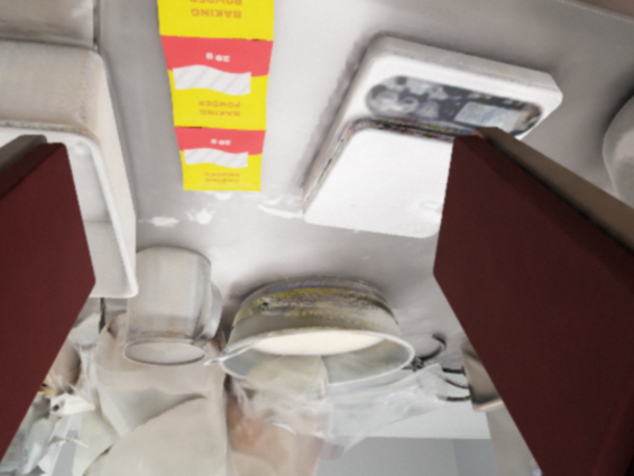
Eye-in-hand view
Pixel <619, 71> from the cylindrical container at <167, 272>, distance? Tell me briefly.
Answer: Straight line: 40.7 centimeters.
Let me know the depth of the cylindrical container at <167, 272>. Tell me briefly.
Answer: Depth: 49.6 centimeters.
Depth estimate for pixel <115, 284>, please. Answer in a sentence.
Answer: Pixel <115, 284> sits about 43.2 centimeters away.
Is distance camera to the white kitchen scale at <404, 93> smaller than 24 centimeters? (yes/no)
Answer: No
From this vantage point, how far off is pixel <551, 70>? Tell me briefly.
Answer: Roughly 33.8 centimeters from the viewpoint.
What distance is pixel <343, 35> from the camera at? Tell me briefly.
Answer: Maybe 30.1 centimeters.
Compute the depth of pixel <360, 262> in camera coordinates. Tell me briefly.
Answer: 57.1 centimeters from the camera.
